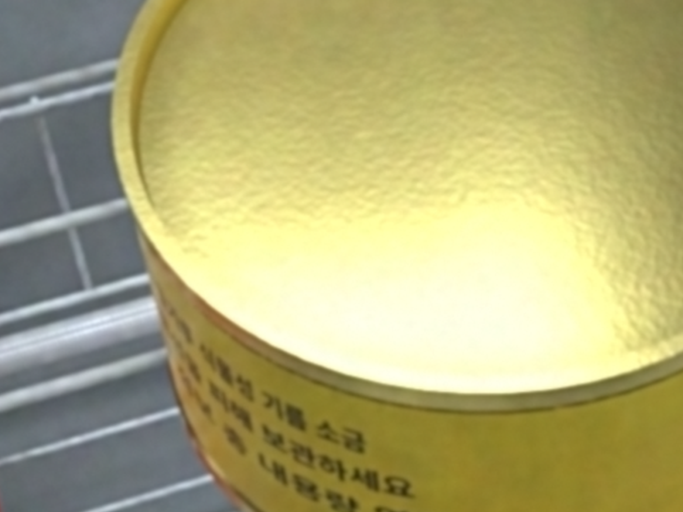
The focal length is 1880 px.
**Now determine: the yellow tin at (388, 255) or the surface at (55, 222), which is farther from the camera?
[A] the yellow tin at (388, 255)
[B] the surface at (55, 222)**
B

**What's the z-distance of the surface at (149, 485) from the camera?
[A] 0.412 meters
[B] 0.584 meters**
B

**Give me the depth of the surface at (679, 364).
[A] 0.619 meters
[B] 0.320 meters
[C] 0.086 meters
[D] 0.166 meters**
D

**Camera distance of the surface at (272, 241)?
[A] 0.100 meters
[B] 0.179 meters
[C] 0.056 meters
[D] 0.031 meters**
B

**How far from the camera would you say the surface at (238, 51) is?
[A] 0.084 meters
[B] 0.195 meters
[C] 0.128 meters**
B

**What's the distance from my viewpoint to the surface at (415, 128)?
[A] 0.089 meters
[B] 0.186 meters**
B

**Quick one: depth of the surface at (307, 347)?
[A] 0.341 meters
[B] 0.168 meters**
B

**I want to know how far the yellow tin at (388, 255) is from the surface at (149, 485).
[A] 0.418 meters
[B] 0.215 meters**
A

